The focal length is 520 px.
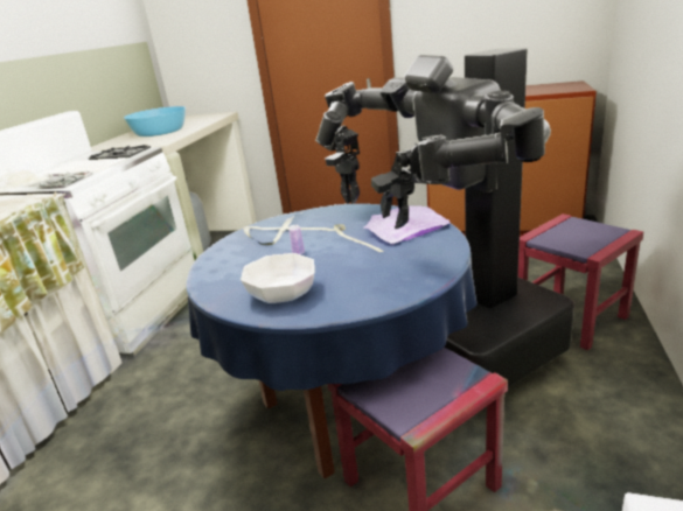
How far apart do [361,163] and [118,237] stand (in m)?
1.97

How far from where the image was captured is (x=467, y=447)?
194.8 centimetres

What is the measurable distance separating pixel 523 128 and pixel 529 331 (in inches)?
38.47

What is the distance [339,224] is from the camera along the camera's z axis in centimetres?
211.4

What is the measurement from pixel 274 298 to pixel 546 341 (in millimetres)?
1227

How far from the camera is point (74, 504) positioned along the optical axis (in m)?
1.90

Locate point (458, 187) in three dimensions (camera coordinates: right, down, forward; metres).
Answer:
(0.427, -0.250, 1.916)

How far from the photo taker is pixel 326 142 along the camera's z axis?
2.06m

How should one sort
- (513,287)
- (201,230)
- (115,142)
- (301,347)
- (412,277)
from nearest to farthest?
(301,347) → (412,277) → (513,287) → (115,142) → (201,230)

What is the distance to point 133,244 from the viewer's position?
8.974 ft

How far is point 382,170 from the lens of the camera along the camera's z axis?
13.028 feet

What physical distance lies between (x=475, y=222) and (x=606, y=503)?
1.09 m

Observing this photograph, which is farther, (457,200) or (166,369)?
(457,200)

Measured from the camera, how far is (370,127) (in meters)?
3.85

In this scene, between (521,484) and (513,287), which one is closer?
(521,484)

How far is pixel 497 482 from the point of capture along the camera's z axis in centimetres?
174.5

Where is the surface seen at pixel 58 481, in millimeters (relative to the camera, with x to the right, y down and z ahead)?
(-1106, 884, 2013)
